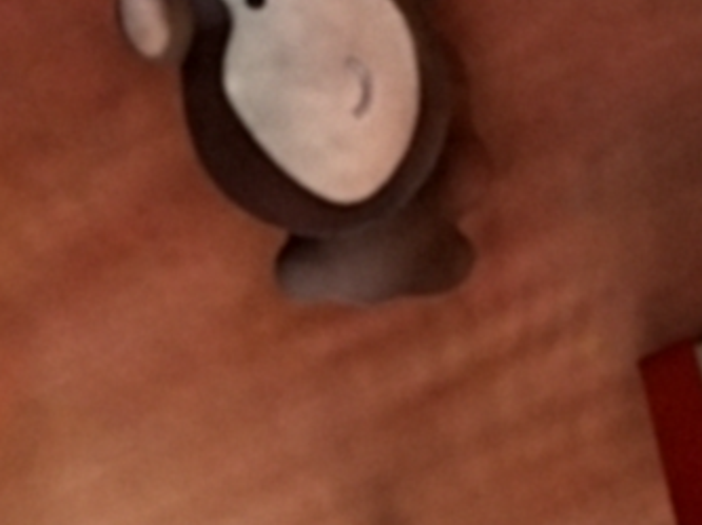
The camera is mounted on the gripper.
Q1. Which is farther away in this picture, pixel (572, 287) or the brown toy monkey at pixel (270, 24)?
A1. Pixel (572, 287)

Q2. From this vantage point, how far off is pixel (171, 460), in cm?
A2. About 25.1 cm

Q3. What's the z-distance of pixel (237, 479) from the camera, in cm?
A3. About 25.2 cm

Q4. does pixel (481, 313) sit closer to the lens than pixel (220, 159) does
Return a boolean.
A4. False

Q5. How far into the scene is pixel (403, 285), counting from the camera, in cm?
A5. About 21.3 cm

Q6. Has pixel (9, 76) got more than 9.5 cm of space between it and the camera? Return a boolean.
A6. True

